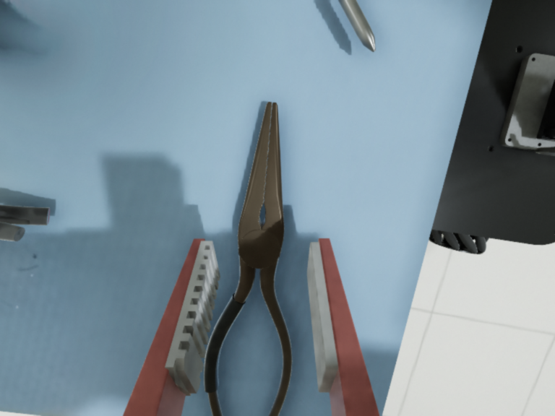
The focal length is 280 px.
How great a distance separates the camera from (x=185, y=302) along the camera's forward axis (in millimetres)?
77

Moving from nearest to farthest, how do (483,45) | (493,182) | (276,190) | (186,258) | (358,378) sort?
(358,378)
(186,258)
(276,190)
(483,45)
(493,182)

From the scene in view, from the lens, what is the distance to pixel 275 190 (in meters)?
0.11

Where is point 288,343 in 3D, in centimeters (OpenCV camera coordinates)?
(0.5, 6.3, 13.0)

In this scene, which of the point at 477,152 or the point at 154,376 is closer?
the point at 154,376

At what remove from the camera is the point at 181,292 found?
0.08m

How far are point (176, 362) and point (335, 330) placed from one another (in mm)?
40

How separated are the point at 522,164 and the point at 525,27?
256 millimetres

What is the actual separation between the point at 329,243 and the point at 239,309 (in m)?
0.06

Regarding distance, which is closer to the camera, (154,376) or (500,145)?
(154,376)

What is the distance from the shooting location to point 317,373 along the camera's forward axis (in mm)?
79

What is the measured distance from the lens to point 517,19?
522mm

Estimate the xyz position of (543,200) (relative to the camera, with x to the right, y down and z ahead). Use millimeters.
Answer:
(557, -16, 583)

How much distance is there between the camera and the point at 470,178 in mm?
577

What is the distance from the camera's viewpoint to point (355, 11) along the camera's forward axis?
0.315ft

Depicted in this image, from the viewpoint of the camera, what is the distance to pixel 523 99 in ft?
1.75

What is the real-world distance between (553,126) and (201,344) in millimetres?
696

